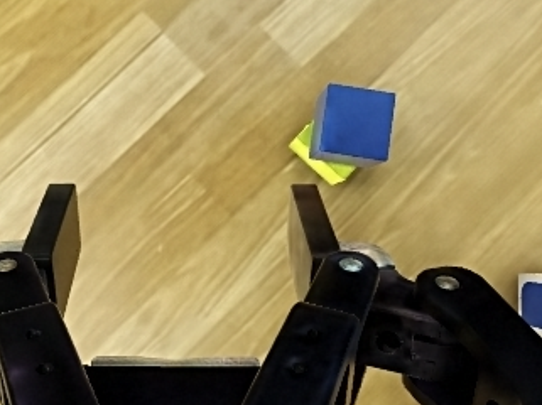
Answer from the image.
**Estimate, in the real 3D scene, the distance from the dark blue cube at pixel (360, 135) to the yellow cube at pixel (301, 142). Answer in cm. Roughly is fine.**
3

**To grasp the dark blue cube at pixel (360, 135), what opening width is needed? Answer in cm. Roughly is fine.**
3

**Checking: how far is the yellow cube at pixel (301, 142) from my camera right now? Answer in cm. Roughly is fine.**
27

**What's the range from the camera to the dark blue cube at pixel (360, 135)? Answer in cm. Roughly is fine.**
24

